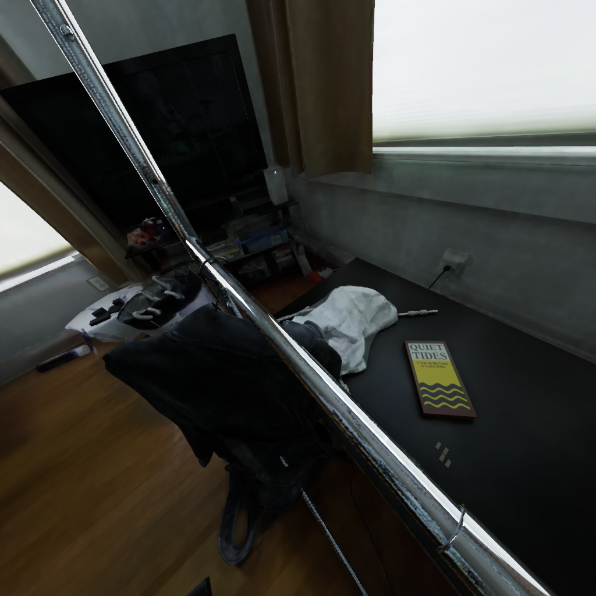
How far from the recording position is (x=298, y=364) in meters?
0.131

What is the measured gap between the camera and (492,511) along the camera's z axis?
0.336 m

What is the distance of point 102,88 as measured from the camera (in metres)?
0.198

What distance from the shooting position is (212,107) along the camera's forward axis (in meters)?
0.978

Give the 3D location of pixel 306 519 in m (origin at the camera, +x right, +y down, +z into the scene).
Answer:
(0.029, 0.753, 0.669)

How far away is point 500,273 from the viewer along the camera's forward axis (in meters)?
0.832

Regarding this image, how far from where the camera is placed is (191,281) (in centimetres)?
110.4

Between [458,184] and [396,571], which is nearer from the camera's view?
[396,571]

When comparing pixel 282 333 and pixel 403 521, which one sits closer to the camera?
pixel 282 333

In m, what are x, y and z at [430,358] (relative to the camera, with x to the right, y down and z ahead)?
(0.345, 0.158, 0.512)

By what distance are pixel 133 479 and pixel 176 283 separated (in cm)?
87.9

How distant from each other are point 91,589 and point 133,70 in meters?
1.922

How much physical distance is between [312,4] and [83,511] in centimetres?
206.1

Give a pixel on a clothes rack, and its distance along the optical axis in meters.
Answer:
(490,566), 0.066 meters

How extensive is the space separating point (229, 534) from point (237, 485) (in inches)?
4.71

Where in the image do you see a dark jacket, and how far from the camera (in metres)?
(212, 403), 0.455 metres

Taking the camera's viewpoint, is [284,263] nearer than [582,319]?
No

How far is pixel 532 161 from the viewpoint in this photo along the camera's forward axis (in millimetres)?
545

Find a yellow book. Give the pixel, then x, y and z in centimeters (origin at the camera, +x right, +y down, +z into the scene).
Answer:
[440, 382], at (34.0, 20.1, 47.0)

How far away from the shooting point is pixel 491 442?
1.300ft
